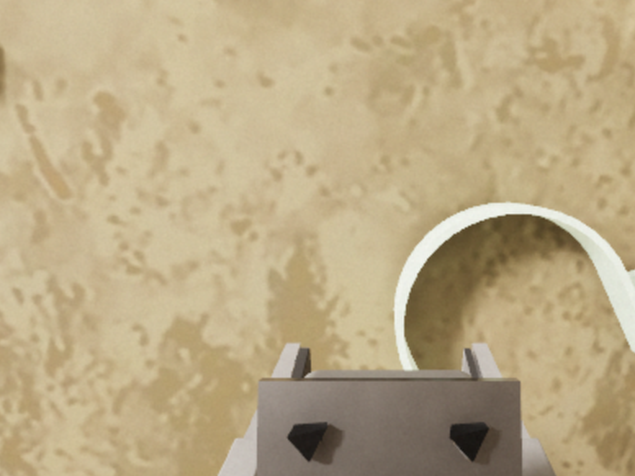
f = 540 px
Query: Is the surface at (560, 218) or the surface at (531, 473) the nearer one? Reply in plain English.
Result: The closer one is the surface at (531, 473).
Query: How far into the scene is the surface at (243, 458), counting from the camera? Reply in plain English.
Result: 11.1 cm, roughly.
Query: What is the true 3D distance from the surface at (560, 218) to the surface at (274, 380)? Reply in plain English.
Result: approx 16.8 cm
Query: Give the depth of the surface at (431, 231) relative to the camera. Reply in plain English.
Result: 22.3 cm, roughly.
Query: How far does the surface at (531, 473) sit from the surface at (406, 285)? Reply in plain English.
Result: Estimated: 10.7 cm.
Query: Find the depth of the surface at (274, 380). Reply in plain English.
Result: The depth is 5.7 cm.
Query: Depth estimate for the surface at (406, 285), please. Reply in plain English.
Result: Around 20.3 cm.
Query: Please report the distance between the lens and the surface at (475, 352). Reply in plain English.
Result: About 14.9 cm.
